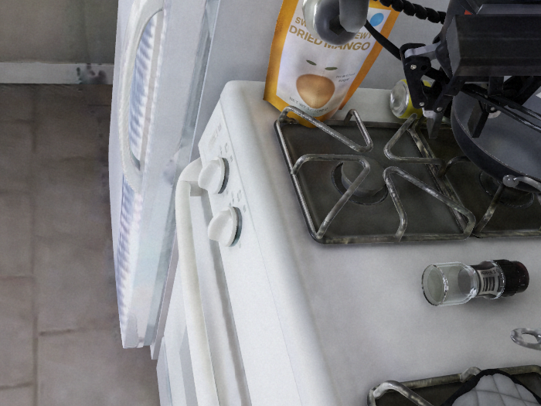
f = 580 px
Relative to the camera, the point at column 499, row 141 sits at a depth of 831 millimeters.
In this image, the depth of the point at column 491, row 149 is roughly 811 millimeters.
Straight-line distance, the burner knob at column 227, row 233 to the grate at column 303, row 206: 103 millimeters.
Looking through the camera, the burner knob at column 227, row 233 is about 725 millimeters away.
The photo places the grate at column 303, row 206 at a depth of 698 millimeters.
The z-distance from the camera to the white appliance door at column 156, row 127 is 908 millimeters.
